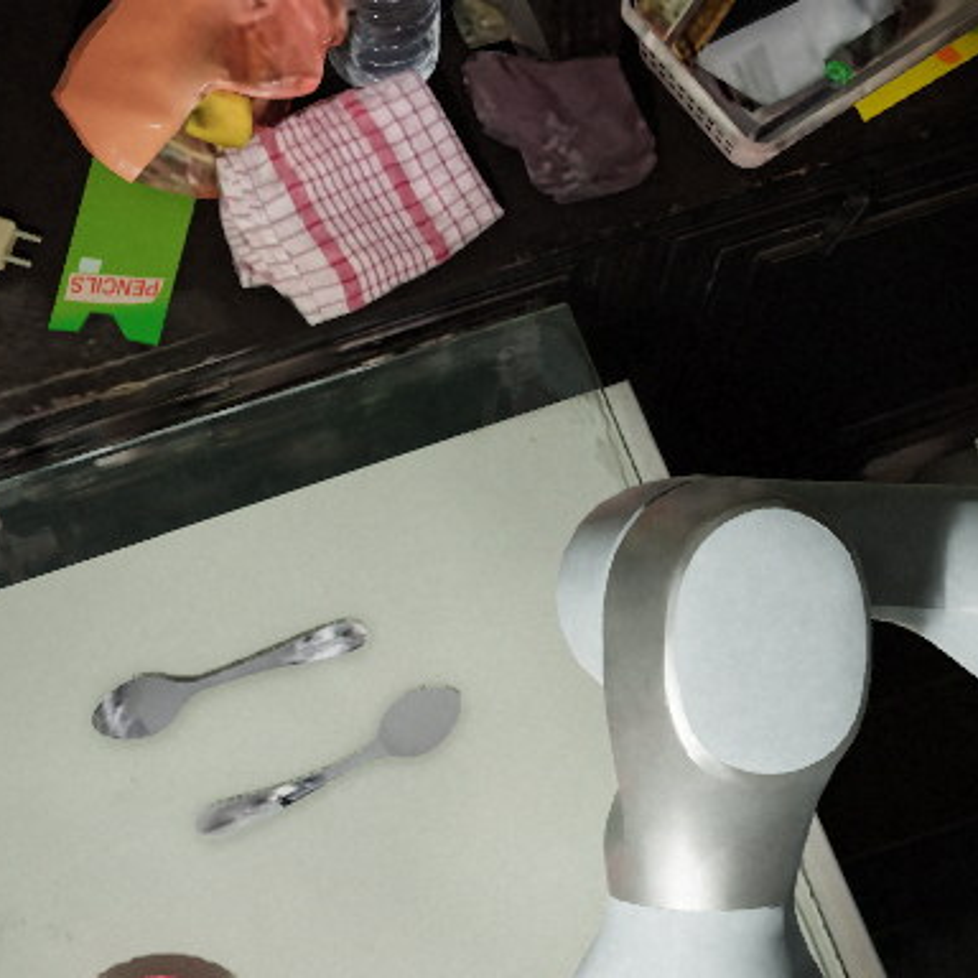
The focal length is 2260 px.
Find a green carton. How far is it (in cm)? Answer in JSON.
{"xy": [146, 222], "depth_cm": 150.5}
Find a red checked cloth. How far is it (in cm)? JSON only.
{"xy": [396, 202], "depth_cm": 149.0}
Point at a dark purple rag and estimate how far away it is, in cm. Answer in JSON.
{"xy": [587, 136], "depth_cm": 150.2}
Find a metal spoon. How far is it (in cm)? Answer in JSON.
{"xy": [416, 719], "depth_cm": 143.6}
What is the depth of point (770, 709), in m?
0.79
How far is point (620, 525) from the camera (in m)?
0.83
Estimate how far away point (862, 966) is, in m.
1.39
